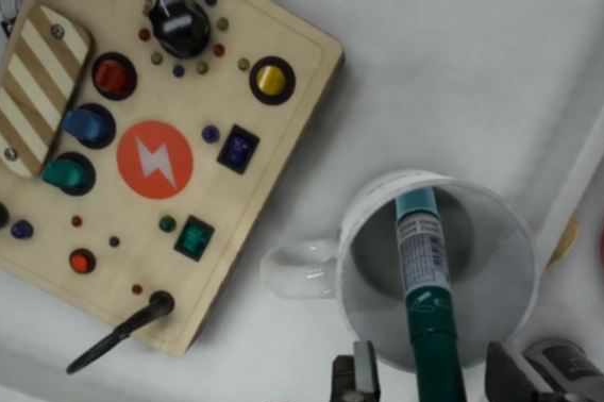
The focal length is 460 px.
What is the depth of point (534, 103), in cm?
25.6
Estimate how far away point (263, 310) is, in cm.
28.8
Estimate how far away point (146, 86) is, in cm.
23.2
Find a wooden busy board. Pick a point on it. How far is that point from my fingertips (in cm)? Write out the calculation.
Where the fingertips would meet: pixel (427, 364), depth ≈ 16.6 cm
Wooden busy board: pixel (119, 183), depth ≈ 24.3 cm
Forward = object depth − fingertip depth = 24.3 − 16.6 = 7.7 cm
Right of the fingertips ≈ -14.8 cm
Down from the fingertips ≈ -7.7 cm
Distance = √(forward² + right² + down²) = √(7.7² + (-14.8)² + (-7.7)²) = 18.4 cm
